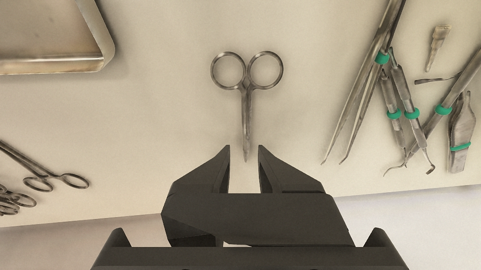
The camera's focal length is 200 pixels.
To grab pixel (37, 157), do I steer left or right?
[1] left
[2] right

1

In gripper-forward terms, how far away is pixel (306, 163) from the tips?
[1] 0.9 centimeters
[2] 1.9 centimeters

2

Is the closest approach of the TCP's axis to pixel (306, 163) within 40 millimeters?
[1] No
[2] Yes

1

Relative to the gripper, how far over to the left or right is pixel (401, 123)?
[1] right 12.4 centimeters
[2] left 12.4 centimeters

1

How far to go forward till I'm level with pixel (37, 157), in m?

0.014 meters

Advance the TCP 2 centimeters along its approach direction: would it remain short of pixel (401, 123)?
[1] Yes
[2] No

2

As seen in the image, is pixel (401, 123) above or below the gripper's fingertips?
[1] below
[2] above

2

